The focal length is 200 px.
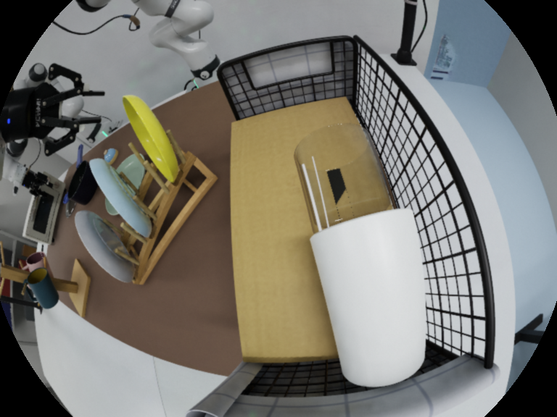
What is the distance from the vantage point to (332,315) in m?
0.105

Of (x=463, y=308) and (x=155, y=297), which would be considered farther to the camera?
(x=155, y=297)

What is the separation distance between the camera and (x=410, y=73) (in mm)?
403

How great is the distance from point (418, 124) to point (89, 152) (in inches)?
54.86

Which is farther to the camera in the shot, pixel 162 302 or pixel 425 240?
pixel 162 302

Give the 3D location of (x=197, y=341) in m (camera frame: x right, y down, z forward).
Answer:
(-0.149, 0.245, 0.296)

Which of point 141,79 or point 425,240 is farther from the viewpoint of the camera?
point 141,79

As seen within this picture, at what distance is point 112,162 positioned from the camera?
0.572m

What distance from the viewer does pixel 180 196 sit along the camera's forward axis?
16.37 inches

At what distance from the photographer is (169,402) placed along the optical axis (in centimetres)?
25.0

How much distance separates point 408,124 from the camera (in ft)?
1.146

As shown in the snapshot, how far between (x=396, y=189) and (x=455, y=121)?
28.5 centimetres

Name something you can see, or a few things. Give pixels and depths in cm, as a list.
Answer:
- wooden plate rack (166, 195): 32.6 cm
- tan box (268, 199): 18.9 cm
- wooden mug stand (81, 277): 41.2 cm
- yellow plate (137, 116): 29.6 cm
- dark saucepan (83, 191): 49.5 cm
- white cylinder (359, 256): 9.2 cm

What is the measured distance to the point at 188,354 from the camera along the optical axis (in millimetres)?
289

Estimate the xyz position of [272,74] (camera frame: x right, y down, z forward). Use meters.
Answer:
(-0.007, -0.151, 0.194)

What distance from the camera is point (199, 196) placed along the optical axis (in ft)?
1.268

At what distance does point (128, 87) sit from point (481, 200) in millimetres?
1945

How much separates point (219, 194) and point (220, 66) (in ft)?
0.852
